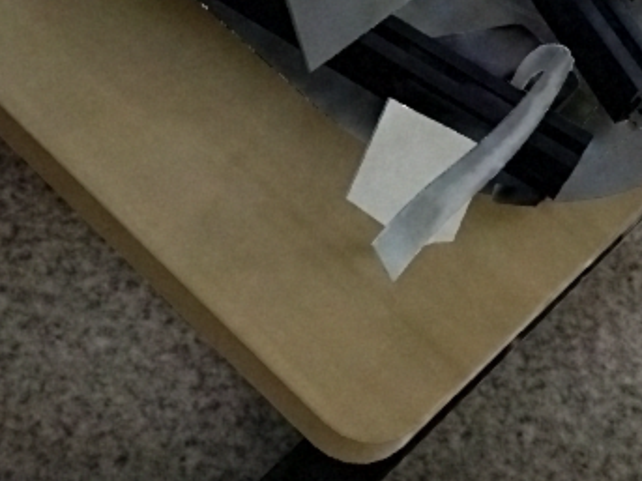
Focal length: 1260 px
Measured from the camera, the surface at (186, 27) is 57.5 cm away.
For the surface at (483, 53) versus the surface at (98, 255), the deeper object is the surface at (98, 255).
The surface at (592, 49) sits 59.4 cm from the camera.
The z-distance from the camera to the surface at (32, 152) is 53.9 cm.
